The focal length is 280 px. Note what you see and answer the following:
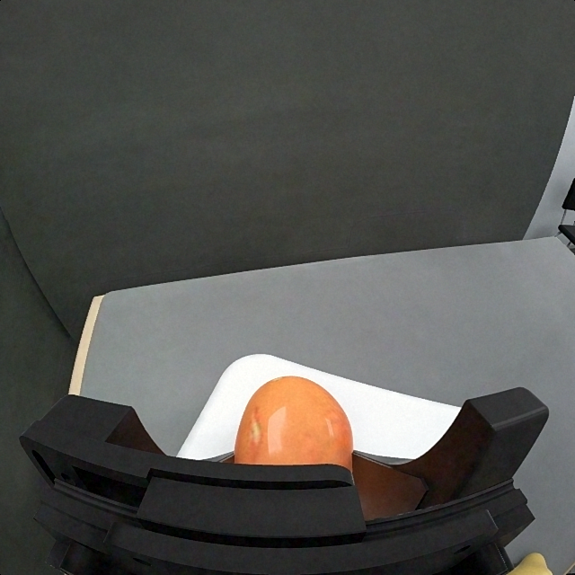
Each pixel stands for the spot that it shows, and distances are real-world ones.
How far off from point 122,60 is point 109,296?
39.4cm

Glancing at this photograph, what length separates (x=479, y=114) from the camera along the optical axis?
0.457 m

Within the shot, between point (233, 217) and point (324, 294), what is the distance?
268mm

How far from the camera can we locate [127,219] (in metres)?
0.492

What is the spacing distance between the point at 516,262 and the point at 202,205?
683mm

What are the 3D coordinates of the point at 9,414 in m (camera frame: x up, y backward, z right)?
(-0.283, -0.351, -0.618)

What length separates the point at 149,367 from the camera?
314 mm

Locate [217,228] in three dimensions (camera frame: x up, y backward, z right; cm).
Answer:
(12.3, -56.2, -14.5)

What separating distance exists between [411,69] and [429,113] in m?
0.106

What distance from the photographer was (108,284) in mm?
588

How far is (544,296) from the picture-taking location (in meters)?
0.402

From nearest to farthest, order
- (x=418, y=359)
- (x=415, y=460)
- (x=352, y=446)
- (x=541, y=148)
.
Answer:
(x=415, y=460) → (x=352, y=446) → (x=418, y=359) → (x=541, y=148)

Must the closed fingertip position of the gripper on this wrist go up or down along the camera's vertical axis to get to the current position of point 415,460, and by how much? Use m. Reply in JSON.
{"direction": "up", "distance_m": 0.046}

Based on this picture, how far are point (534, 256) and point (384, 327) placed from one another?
1.671 feet

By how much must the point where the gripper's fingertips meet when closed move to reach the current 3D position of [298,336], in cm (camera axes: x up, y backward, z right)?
(3.2, -21.7, 1.3)

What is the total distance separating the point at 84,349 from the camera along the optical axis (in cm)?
32.6

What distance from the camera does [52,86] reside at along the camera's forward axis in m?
0.263

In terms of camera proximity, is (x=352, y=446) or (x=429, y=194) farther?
(x=429, y=194)

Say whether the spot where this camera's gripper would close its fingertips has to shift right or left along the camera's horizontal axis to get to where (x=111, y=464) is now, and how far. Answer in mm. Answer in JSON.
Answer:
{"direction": "left", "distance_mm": 28}

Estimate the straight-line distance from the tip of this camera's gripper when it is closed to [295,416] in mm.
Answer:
37

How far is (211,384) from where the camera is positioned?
0.992 ft

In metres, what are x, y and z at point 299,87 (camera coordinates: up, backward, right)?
(0.340, -0.392, 0.021)

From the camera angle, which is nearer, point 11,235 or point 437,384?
point 437,384

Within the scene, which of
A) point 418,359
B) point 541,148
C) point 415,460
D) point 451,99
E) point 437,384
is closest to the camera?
point 415,460

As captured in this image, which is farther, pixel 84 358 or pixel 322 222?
pixel 322 222

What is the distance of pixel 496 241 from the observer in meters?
0.789

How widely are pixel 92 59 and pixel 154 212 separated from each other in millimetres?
325
